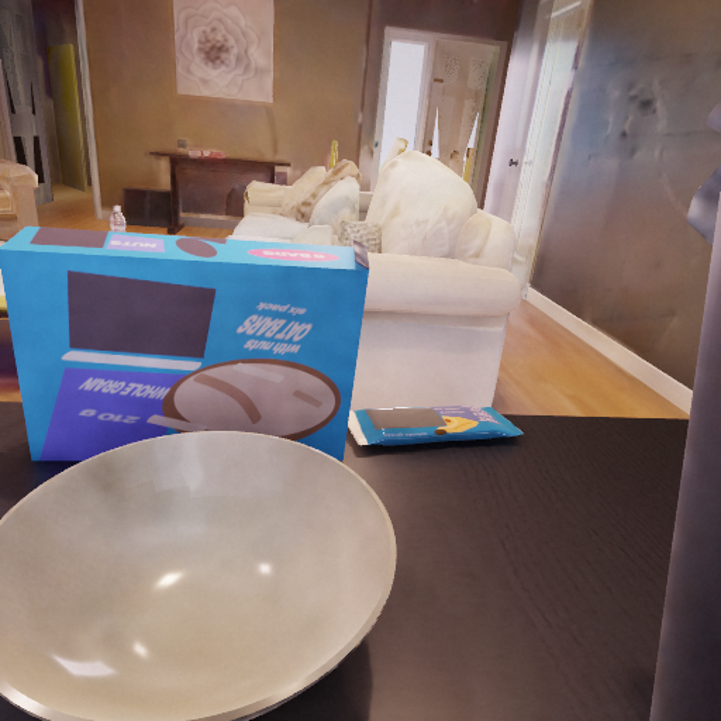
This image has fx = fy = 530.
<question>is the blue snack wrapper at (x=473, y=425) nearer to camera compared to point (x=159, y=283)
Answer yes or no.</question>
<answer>no</answer>
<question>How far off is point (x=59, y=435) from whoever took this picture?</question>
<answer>around 346 mm</answer>
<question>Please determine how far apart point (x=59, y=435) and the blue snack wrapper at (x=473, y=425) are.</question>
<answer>around 299 mm</answer>
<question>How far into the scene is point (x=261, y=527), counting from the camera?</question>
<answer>around 285 mm</answer>
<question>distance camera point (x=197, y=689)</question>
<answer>around 210 mm</answer>
